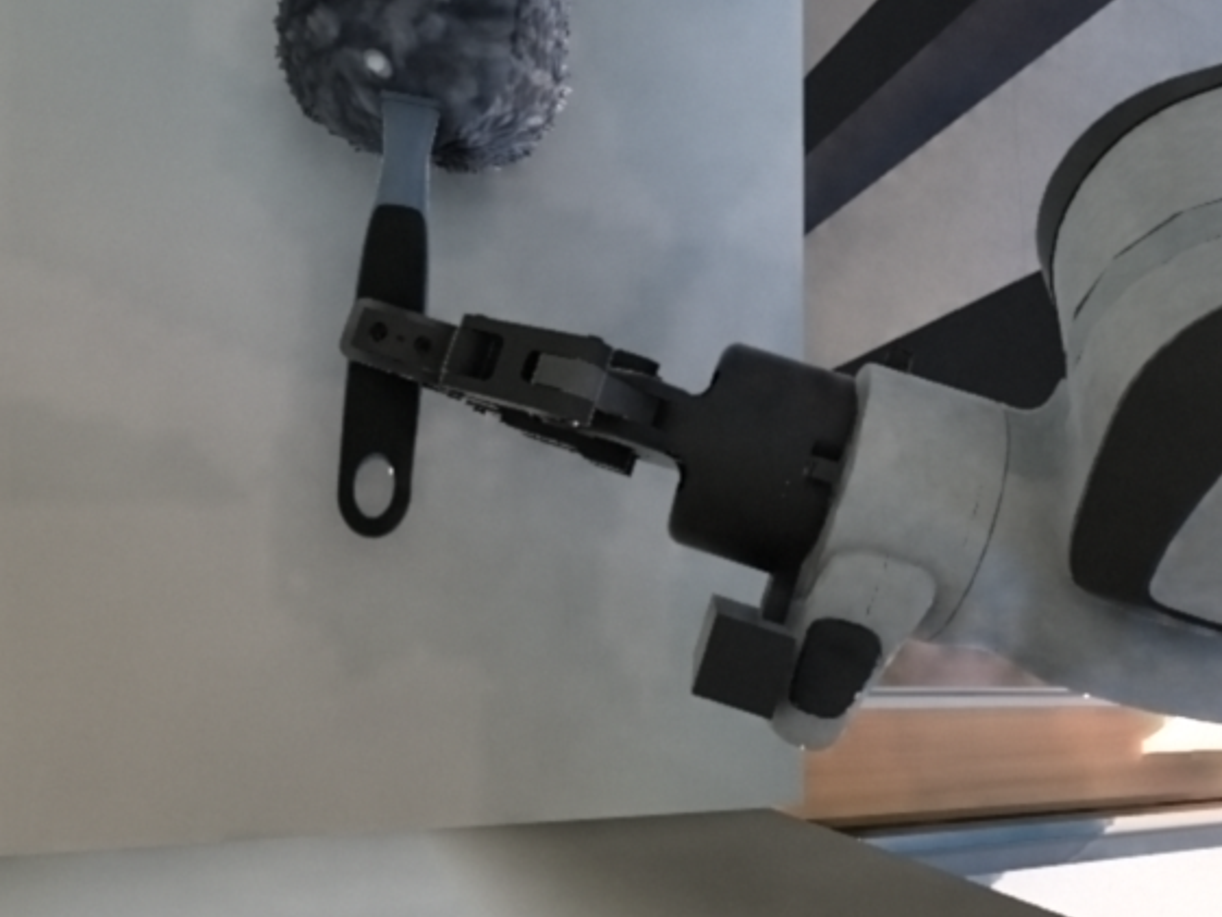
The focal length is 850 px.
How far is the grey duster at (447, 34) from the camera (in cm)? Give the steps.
Actual size ≈ 10.8 cm
Endpoints: (276, 31), (566, 37)
Size in the image = sqrt((566 - 276)^2 + (37 - 31)^2) = 290 px
Depth = focal length * actual size / size in the image = 850 * 10.8 / 290 = 31.7 cm
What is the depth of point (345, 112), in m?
0.33
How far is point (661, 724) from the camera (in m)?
0.40
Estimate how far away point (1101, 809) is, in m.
1.05
